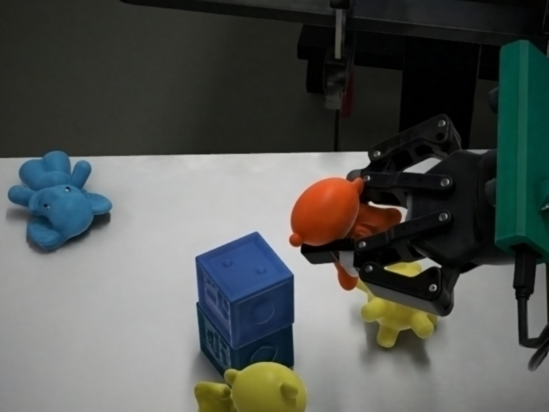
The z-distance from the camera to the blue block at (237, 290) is four feet.
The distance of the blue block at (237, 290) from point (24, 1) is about five feet.
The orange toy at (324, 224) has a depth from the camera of three feet.
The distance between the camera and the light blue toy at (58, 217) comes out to four feet.
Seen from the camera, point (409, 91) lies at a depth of five feet.
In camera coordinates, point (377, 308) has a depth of four feet.
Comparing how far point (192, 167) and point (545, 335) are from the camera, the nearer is point (545, 335).
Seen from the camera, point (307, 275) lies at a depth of four feet.
